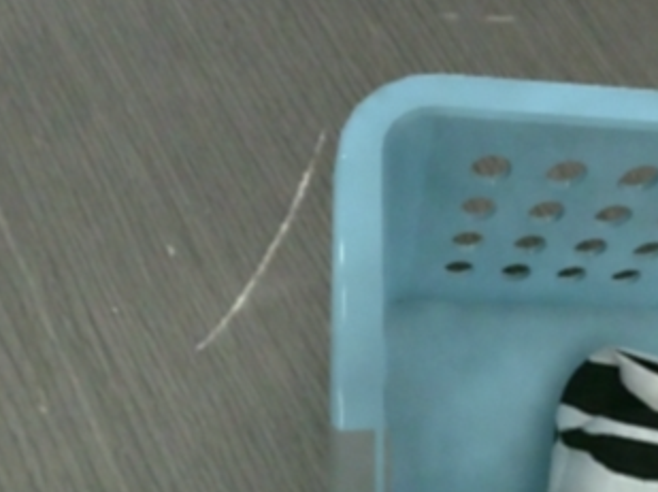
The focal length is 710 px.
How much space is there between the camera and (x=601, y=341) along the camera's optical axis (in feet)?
0.66

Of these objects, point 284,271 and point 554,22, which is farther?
point 554,22

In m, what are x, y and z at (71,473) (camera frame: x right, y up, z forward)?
(-0.068, -0.061, 0.185)

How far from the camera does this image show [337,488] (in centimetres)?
9.8

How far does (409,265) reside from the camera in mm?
180

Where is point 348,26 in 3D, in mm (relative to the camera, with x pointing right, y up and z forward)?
(7, 71, 246)

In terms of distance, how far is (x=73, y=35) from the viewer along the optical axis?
23.9 centimetres

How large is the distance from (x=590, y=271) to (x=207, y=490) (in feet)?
0.38

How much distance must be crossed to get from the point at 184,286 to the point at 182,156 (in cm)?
4.2

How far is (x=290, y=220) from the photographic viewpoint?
21.7cm

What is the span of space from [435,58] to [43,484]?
0.18 metres

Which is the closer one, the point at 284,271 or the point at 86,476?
the point at 86,476

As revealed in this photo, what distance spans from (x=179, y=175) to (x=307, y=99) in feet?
0.16

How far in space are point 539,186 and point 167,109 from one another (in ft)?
0.42

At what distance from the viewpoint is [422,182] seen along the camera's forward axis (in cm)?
14.7

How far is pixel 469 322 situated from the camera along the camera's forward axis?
0.652 ft

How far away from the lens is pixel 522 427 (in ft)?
0.61

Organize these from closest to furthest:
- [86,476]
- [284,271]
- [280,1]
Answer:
[86,476] < [284,271] < [280,1]

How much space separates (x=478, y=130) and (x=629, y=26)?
15.3 centimetres

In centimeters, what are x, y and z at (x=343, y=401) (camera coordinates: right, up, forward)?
(0.2, -2.3, 10.4)

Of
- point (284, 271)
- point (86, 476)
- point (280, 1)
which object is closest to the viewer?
point (86, 476)

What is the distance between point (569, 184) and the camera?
0.486 ft
